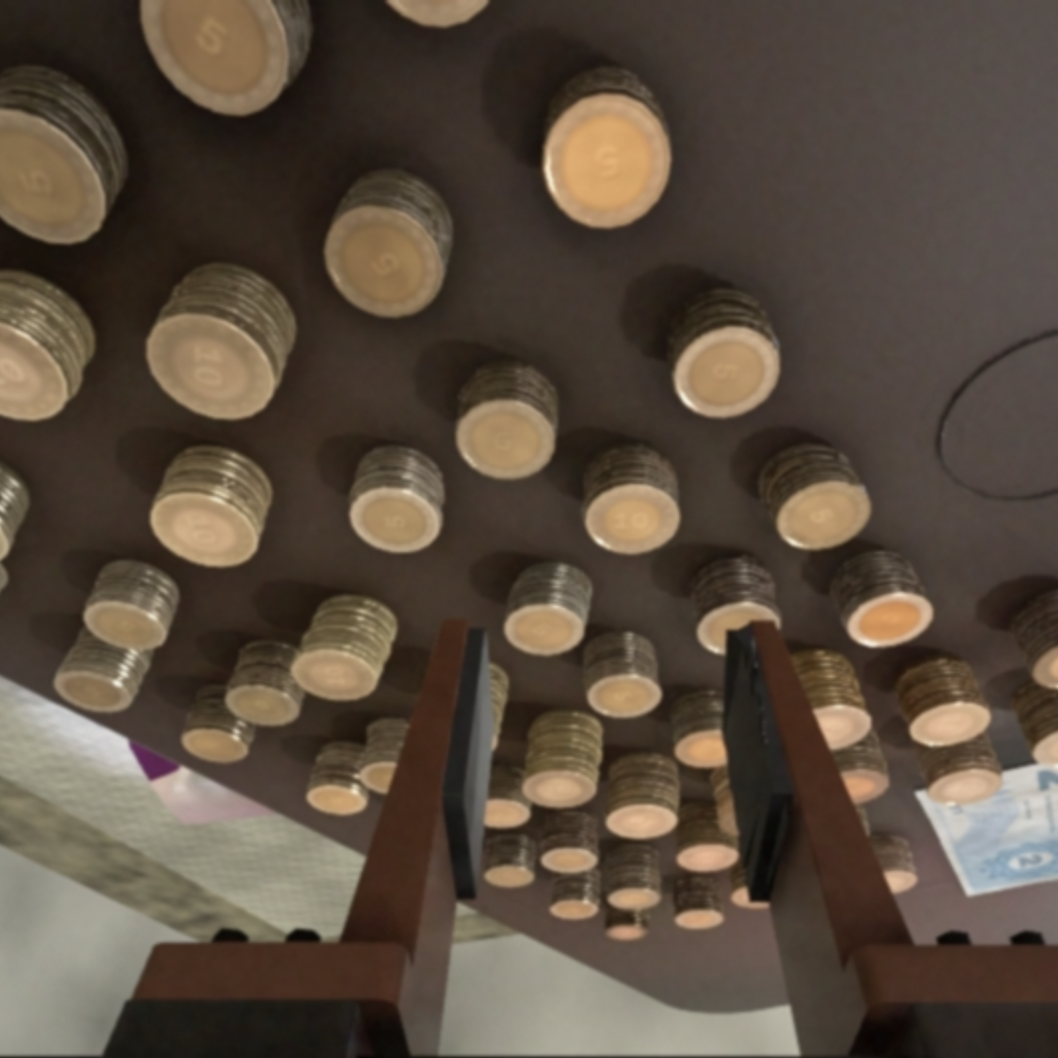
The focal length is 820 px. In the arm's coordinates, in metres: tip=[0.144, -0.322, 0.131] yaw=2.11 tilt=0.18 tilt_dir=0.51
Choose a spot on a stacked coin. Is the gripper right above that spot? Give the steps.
Stacked coin: at (582, 162)
Going straight down, the gripper lands at: (599, 371)
Gap right in the picture ≈ -0.005 m
Gap up in the picture ≈ 0.059 m
Picture right, in the arm's axes = (cos(yaw), sin(yaw)) = (cos(2.11), sin(2.11)) = (-0.513, 0.858)
Picture up, in the arm's axes = (-sin(yaw), cos(yaw)) = (-0.858, -0.513)
Move = gap right × picture right + gap up × picture up = -0.005 × (-0.513, 0.858) + 0.059 × (-0.858, -0.513) = (-0.048, -0.035) m
New position = tip + move = (0.144, -0.322) + (-0.048, -0.035) = (0.096, -0.357) m
Length of the move = √((-0.048)² + (-0.035)²) = 0.059 m
Lined up (within 0.02 m)? 0.059 ≥ 0.02, so no
